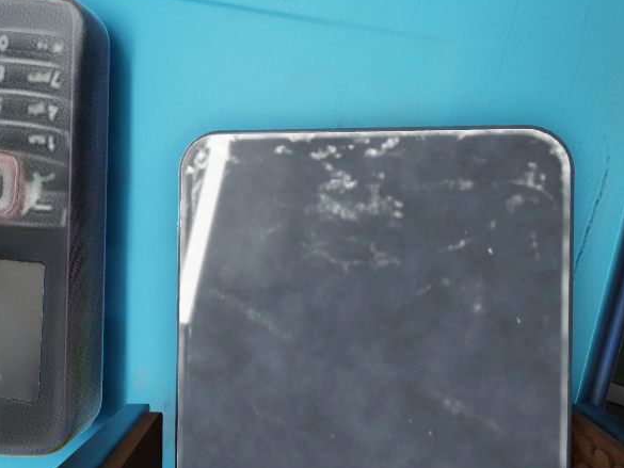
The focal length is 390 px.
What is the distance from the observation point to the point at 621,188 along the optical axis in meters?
0.077

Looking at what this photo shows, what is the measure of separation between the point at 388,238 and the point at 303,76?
1.60 inches

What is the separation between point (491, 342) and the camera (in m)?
0.073

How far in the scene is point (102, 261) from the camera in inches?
3.51

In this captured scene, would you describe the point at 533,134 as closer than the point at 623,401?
Yes

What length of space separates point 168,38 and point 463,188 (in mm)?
74

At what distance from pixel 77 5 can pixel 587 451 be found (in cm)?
13.0

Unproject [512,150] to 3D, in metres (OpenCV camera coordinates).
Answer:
(0.036, -0.015, 0.070)

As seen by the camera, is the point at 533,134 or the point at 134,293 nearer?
the point at 533,134

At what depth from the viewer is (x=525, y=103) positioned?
78 millimetres

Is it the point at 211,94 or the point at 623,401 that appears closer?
the point at 211,94

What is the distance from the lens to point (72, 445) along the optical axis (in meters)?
0.097

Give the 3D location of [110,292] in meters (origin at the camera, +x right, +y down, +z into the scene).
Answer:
(-0.049, 0.014, 0.093)

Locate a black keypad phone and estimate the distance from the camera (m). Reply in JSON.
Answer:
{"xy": [37, 149], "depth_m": 0.080}

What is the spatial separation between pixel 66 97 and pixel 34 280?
3.9 centimetres

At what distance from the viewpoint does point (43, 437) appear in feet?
0.272

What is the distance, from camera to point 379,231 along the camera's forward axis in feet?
0.244

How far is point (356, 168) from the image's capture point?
7.4cm
